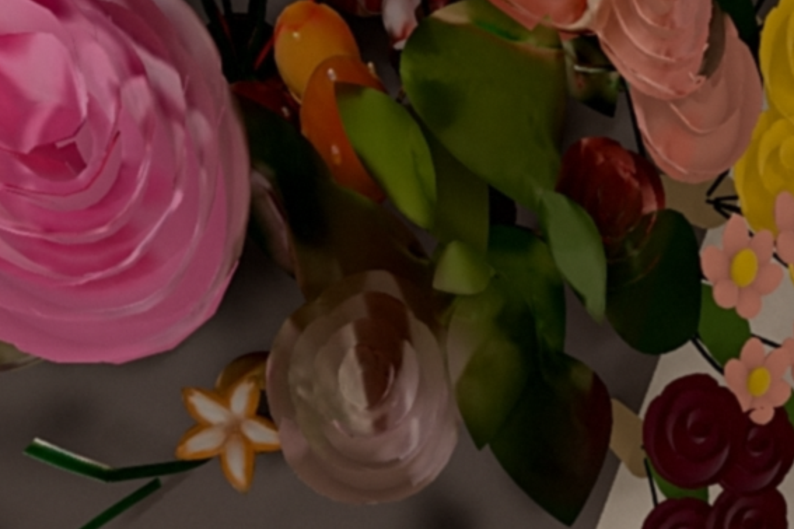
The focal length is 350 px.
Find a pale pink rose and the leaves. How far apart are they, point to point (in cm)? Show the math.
Pale pink rose: pixel (359, 382), depth ≈ 17.6 cm
Leaves: pixel (488, 351), depth ≈ 17.4 cm
Gap across the image ≈ 6.6 cm
Depth gap = 17.6 - 17.4 = 0.2 cm
Distance = √(gap across the image² + depth gap²) = √(6.6² + 0.2²) = 6.6 cm
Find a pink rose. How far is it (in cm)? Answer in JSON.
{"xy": [32, 209], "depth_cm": 10.8}
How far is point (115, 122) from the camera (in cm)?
10.1
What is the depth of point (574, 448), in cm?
21.0
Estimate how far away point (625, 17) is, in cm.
13.9
